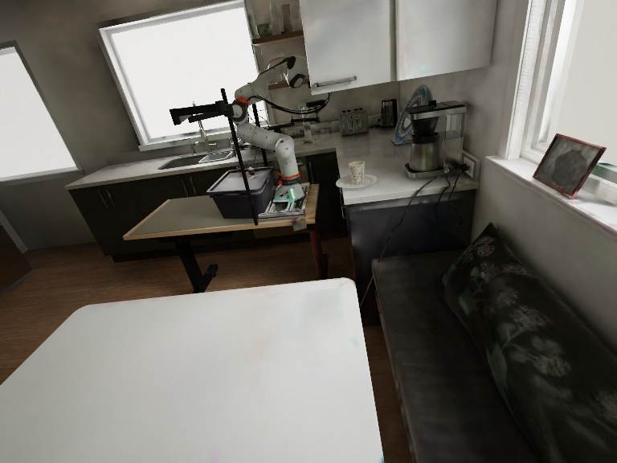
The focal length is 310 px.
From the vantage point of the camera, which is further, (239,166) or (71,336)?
(239,166)

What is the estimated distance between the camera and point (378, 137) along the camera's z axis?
2577mm

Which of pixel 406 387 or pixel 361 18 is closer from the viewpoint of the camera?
pixel 406 387

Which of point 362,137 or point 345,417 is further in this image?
point 362,137

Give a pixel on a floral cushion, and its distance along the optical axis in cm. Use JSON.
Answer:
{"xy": [512, 313], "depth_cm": 97.0}

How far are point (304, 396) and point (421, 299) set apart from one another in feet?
2.517

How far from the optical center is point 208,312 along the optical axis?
120.9 centimetres

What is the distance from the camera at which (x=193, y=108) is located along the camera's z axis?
3.508ft

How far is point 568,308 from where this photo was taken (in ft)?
3.001

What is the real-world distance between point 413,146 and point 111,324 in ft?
5.304

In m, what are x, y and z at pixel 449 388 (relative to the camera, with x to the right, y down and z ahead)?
(0.463, 0.516, 1.002)

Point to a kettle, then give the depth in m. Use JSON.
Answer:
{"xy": [390, 121], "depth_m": 2.729}

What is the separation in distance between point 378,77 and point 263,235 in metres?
1.951

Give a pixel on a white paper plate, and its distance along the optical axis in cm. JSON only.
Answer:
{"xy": [340, 183], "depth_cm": 171.5}

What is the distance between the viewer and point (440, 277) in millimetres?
1425

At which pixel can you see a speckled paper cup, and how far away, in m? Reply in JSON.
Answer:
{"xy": [357, 174], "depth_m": 1.641}

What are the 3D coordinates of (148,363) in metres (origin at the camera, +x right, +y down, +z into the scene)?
(-0.538, 0.444, 1.025)

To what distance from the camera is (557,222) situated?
38.12 inches

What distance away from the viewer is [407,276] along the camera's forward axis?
1.535 meters

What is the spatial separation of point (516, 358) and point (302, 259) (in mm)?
2034

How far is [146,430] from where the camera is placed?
82.0 centimetres
